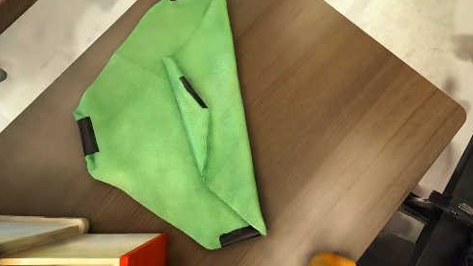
Input: What's the distance from my viewpoint to the green cloth near (137,132)?
Output: 30.0 centimeters.
Input: The green cloth near (137,132) width?
Output: 20.5 centimeters.
